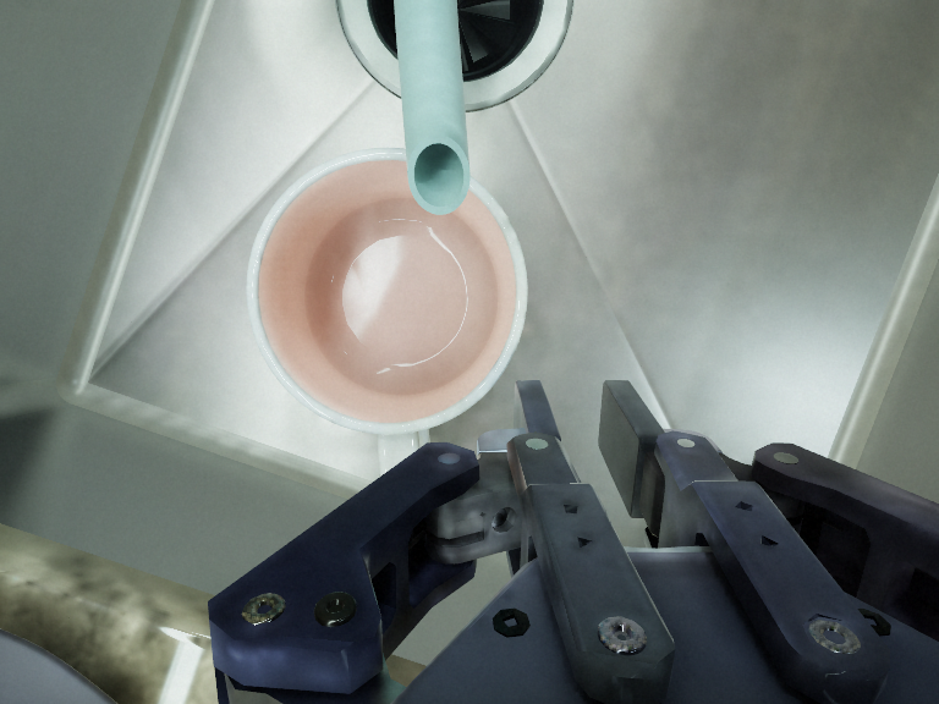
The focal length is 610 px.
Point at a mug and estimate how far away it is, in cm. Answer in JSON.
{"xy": [380, 308], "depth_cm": 30.4}
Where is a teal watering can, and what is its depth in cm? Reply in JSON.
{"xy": [437, 91], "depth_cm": 13.4}
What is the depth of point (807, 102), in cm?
30.9
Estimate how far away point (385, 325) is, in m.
0.304
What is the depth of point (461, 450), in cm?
12.4
